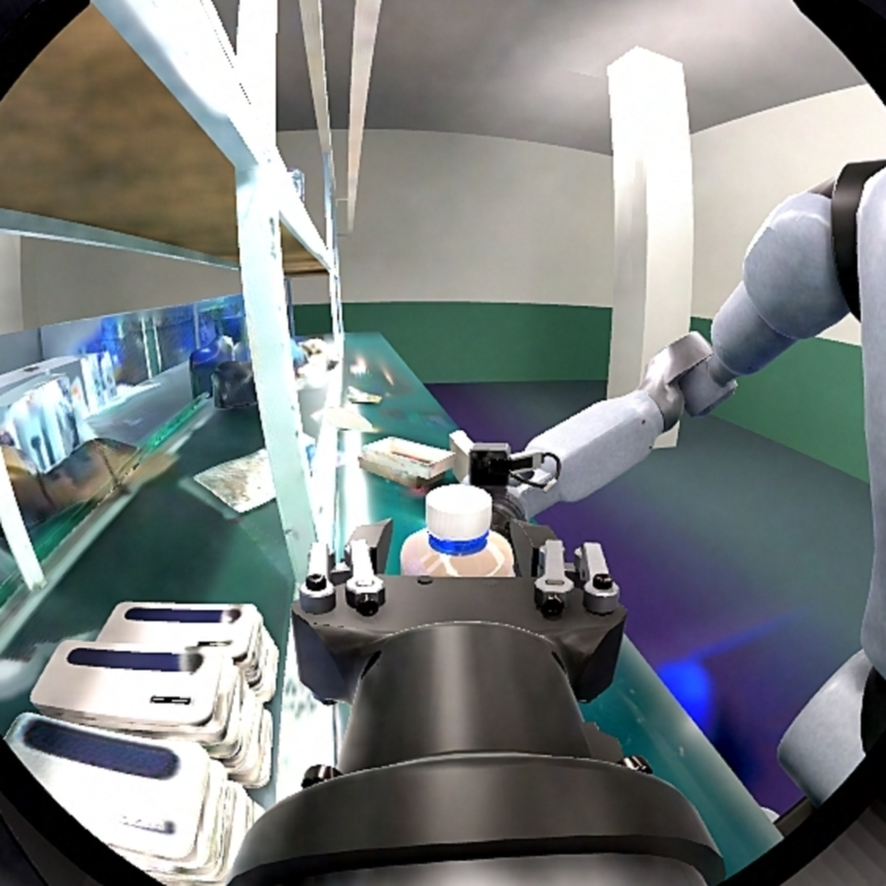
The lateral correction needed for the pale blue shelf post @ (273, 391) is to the left.
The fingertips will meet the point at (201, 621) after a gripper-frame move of 23.2 centimeters to the left, 15.1 centimeters down and 12.4 centimeters forward.
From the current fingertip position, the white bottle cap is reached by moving 0.2 centimeters to the right, 0.6 centimeters up and 1.1 centimeters forward.
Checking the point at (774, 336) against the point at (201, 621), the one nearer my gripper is the point at (201, 621).
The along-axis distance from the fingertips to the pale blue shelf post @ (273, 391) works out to 23.4 centimeters.
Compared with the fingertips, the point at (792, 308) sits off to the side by 28.6 centimeters to the right.
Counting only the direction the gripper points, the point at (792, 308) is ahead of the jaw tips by 8.2 centimeters.
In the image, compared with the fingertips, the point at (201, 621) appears lower.
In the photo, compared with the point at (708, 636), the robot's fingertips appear higher.
